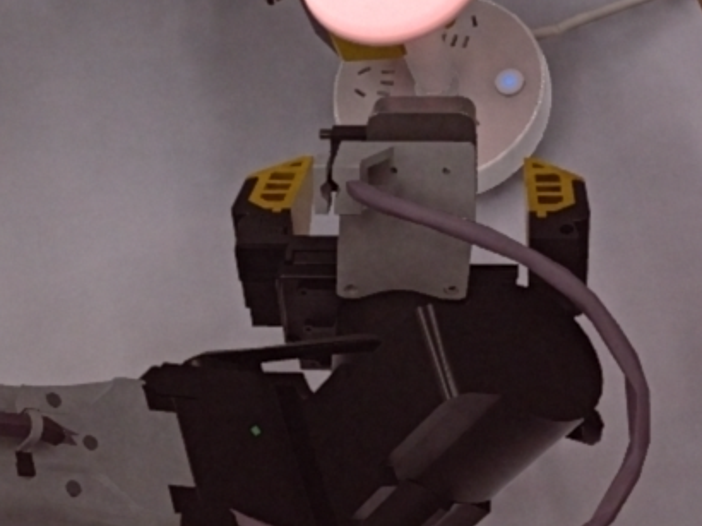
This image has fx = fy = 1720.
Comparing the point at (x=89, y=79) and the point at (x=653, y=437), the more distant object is the point at (x=89, y=79).
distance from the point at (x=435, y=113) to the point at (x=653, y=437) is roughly 10.1 inches
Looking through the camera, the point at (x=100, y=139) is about 38.7 inches away.
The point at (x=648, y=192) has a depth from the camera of 35.5 inches.
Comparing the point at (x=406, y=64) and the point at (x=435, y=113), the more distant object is the point at (x=406, y=64).
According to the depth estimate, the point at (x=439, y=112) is 25.8 inches from the camera.
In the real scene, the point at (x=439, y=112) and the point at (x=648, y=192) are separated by 10.9 inches, point to point.
